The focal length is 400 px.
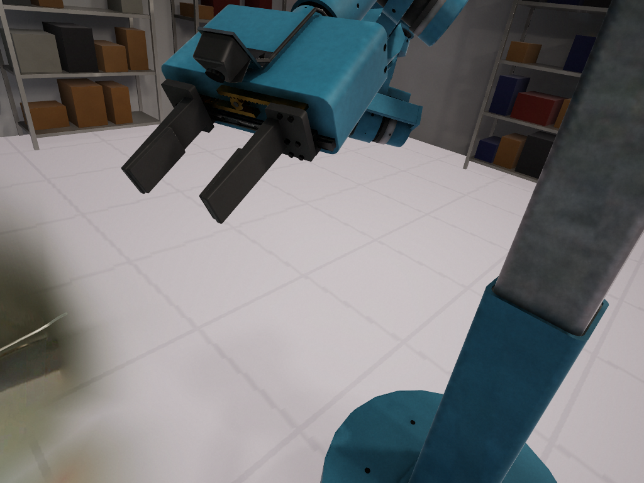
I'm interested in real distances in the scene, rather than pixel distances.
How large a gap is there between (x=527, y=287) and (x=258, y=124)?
0.454m

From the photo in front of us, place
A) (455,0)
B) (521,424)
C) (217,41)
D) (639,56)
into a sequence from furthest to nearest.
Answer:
1. (521,424)
2. (639,56)
3. (455,0)
4. (217,41)

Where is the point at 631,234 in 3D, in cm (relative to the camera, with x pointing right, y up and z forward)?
(35.1, 0.7, 45.5)

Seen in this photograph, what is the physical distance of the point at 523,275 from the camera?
1.819 feet

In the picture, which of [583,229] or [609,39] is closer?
[609,39]

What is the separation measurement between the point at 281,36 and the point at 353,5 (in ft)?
0.260

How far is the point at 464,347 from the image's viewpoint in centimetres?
65.4

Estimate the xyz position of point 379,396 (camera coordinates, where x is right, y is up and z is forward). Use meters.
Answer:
(0.156, -0.422, 1.090)

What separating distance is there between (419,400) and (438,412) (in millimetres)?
380

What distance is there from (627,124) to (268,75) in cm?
39.8

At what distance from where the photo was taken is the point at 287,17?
0.295 m

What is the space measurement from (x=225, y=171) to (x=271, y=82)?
68 millimetres

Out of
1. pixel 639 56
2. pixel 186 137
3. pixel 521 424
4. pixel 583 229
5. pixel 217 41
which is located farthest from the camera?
pixel 521 424

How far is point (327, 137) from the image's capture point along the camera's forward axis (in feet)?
0.859

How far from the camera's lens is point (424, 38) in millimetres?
392

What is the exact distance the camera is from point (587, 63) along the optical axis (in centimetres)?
44.1

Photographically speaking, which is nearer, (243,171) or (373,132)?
(243,171)

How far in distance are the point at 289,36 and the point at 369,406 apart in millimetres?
987

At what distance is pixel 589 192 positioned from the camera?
1.541 ft

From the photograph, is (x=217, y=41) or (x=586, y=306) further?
(x=586, y=306)

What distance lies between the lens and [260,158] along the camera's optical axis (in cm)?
24.8

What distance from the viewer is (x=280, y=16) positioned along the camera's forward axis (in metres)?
0.298

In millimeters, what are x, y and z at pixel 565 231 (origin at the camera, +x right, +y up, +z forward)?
(304, 12, 500)
